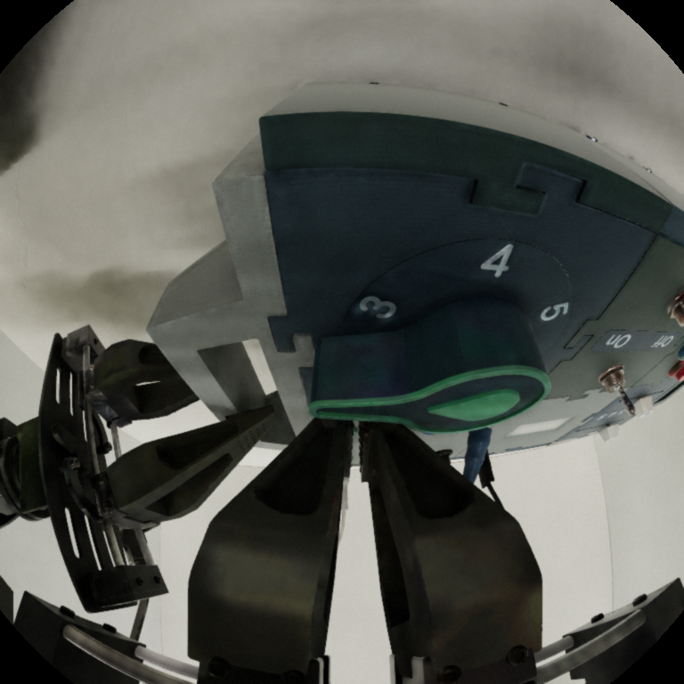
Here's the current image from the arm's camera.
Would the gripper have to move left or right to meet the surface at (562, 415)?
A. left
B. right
B.

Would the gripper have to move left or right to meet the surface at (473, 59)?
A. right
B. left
A.

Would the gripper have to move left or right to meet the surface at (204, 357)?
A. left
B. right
A.

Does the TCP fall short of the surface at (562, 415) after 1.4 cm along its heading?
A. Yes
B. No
A.

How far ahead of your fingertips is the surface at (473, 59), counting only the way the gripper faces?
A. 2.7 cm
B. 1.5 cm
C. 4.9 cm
C.

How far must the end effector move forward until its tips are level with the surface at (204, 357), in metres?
0.006 m

